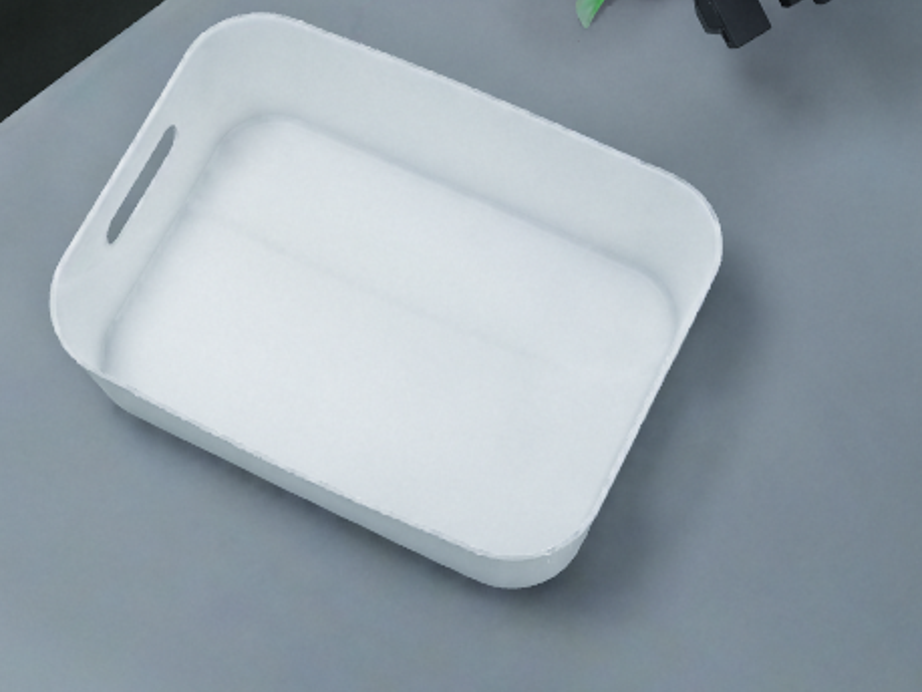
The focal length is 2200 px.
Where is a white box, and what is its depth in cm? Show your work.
Pixel: (429, 228)
Opposite edges: (122, 156), (647, 414)
Size in pixels = √((647 - 122)² + (414 - 156)²) = 585 px
Physical size ≈ 28.7 cm
Depth = focal length · physical size / size in pixels = 2200 · 28.7 / 585 = 107.9 cm
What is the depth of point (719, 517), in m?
1.063
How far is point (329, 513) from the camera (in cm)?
107.8
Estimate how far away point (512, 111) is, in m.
1.056
